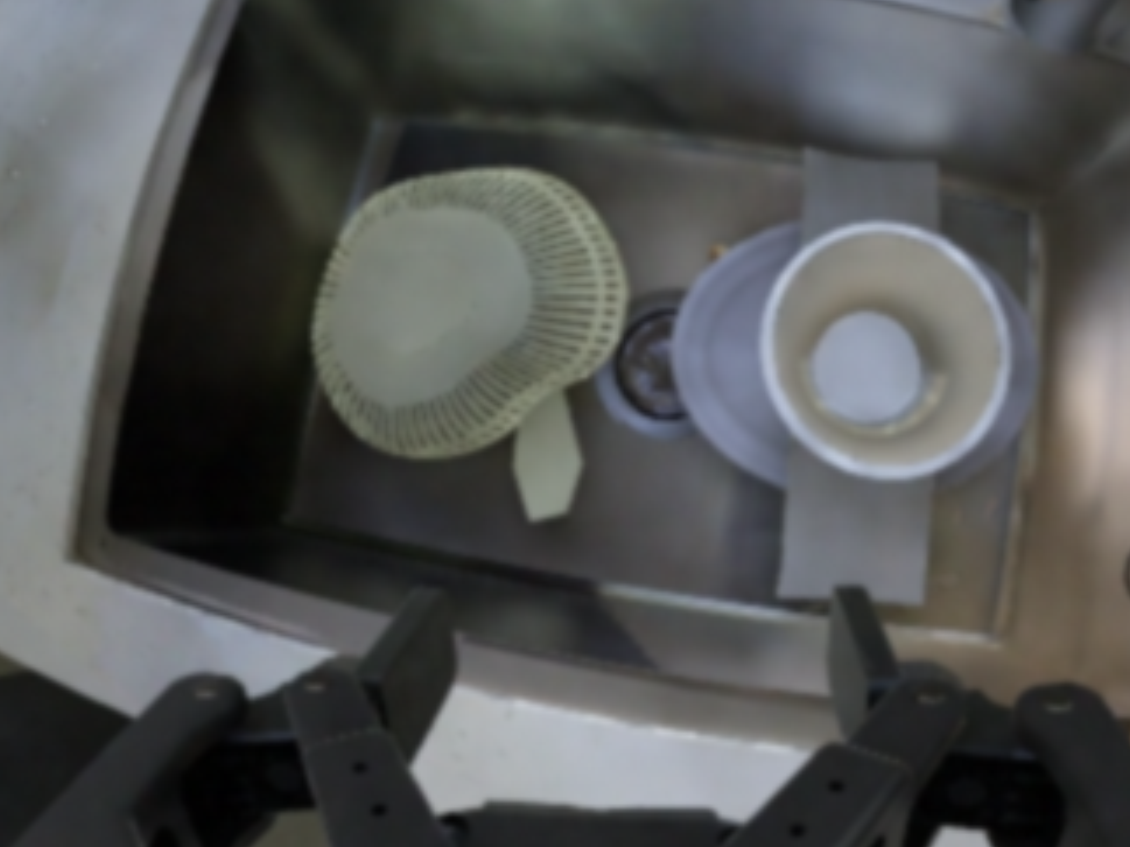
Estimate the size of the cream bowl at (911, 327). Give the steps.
True size ≈ 15.2 cm
Edge pixels: (885, 224), (885, 478)
Apparent size = 478 - 224 = 254 px
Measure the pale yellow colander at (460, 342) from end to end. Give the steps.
True size ≈ 20.0 cm
Edge pixels: (427, 457), (512, 168)
Apparent size = √((512 - 427)² + (457 - 168)²) = 301 px
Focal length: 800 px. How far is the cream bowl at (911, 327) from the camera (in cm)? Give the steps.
Depth = focal length · true size / apparent size = 800 · 15.2 / 254 = 47.9 cm
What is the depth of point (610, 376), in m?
0.58
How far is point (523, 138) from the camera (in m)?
0.60
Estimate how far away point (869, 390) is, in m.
0.51
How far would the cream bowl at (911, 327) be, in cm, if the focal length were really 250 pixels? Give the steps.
Depth = focal length · true size / apparent size = 250 · 15.2 / 254 = 15.0 cm
